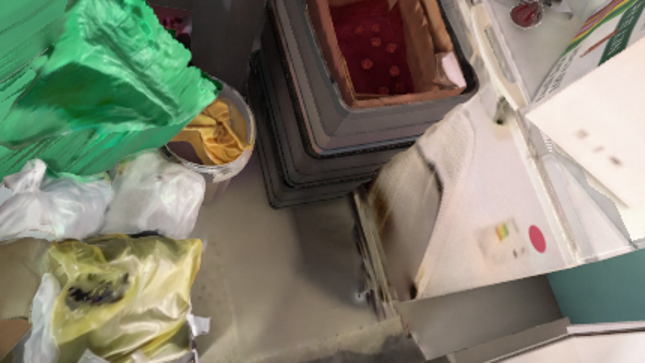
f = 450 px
When the stuffed white plastic bag at (x=161, y=182) and the point at (x=89, y=147) are compared by distance to the camera, the closer is the point at (x=89, y=147).
Looking through the camera, the white knotted bag at (x=53, y=209) is about 1002 millimetres away.
Of the yellow plastic bag at (x=152, y=309) and the point at (x=23, y=236), nearest the camera position is the point at (x=23, y=236).
Weighing the dark grey plastic crates at (x=344, y=132) against the point at (x=623, y=96) for camera distance, the nearer is the point at (x=623, y=96).
Judging by eye, the point at (x=473, y=81) is 1153 millimetres from the camera.
The straight-line distance between the point at (x=114, y=213) and the stuffed white plastic bag at (x=161, y=182) is 158 millimetres.
From the lens, the point at (x=114, y=213) is about 1171 millimetres away.
